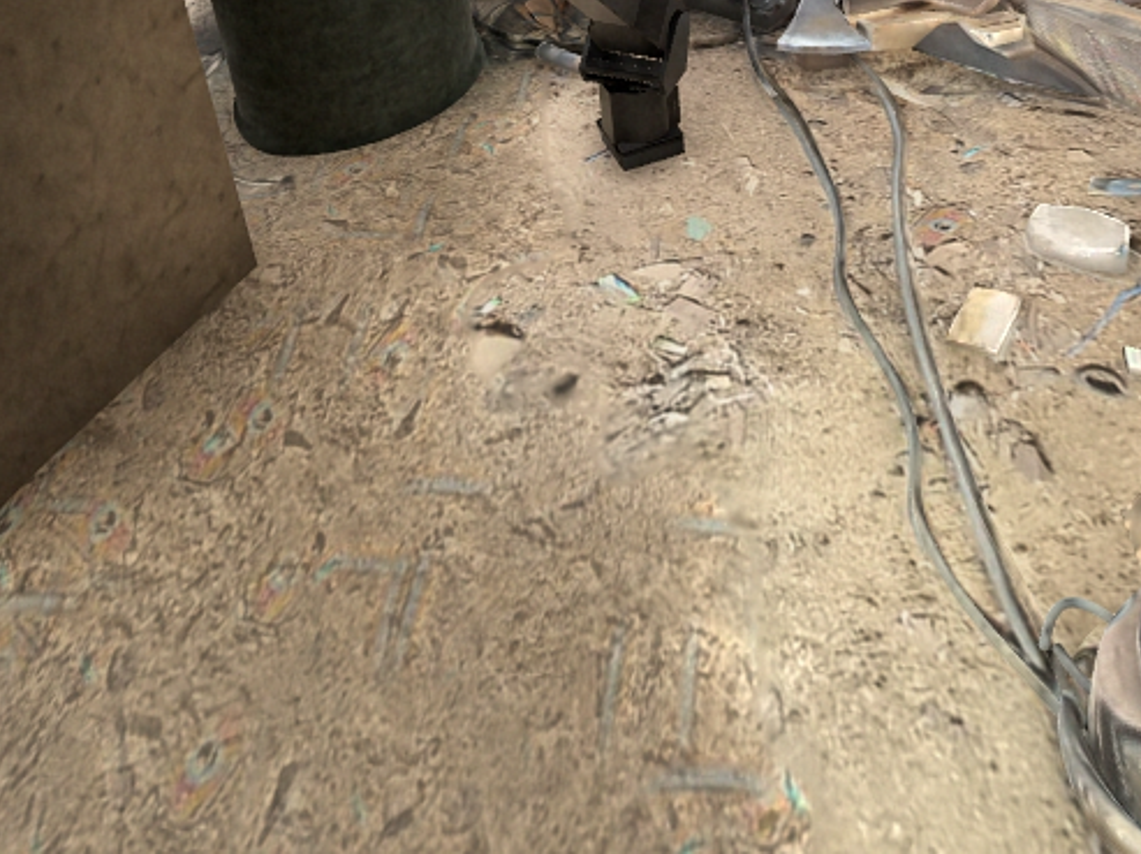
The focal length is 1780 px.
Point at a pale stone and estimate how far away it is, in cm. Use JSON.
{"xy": [1051, 237], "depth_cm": 148.9}
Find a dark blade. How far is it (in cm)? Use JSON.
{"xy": [1040, 65], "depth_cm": 168.0}
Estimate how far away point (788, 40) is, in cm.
171.4
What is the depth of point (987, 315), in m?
1.426
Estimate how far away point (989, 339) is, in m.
1.408
